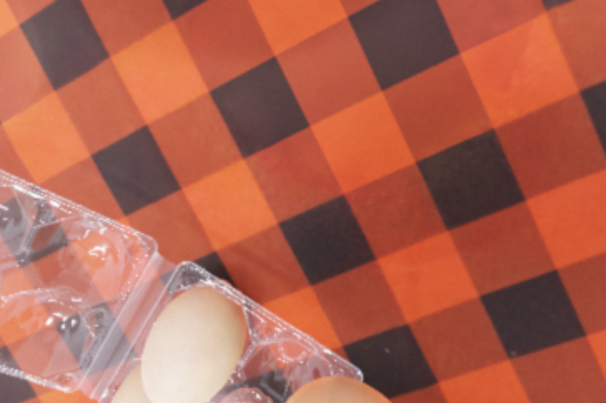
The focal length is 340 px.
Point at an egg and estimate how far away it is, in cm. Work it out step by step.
Position in the image: (198, 317)
Edges: (151, 327), (231, 376)
Span in the image = sqrt((231 - 151)^2 + (376 - 327)^2) = 94 px
Real span: about 4.2 cm
Depth = focal length * real span / span in the image = 340 * 4.2 / 94 = 15.2 cm
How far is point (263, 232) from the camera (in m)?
0.191
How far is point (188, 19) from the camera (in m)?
0.178
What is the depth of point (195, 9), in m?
0.176
